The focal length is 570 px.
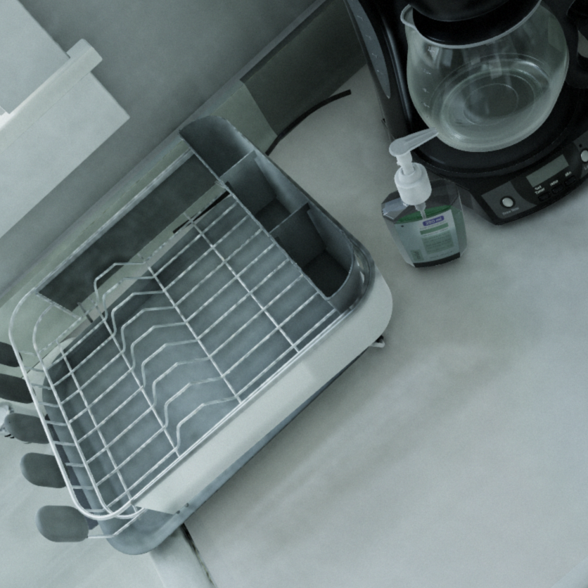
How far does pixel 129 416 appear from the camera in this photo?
2.177 feet

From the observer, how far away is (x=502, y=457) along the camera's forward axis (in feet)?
1.69

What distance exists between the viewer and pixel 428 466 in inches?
21.04

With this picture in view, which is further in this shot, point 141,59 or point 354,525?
point 141,59

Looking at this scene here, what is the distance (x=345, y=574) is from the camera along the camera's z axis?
20.45 inches

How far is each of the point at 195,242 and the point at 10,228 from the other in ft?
0.72

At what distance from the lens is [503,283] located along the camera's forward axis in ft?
1.92

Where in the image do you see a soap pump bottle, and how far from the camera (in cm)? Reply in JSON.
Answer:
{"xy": [424, 222], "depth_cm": 54.9}

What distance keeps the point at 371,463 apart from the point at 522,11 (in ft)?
1.39

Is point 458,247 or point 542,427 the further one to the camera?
point 458,247

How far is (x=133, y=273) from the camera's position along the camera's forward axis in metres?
0.79

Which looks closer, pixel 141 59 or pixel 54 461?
pixel 54 461

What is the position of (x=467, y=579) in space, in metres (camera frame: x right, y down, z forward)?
(0.147, 0.243, 0.483)

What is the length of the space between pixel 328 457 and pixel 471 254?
0.861 feet

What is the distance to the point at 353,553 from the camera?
525 mm

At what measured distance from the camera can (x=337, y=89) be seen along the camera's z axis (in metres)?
0.80

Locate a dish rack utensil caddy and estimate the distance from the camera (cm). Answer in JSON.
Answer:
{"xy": [285, 229], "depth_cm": 54.5}

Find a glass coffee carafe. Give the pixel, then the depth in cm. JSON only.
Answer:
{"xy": [466, 93], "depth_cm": 52.8}

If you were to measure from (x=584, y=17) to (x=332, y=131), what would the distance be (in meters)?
0.32

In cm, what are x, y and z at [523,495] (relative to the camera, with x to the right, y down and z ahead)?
(19.9, 17.5, 49.5)
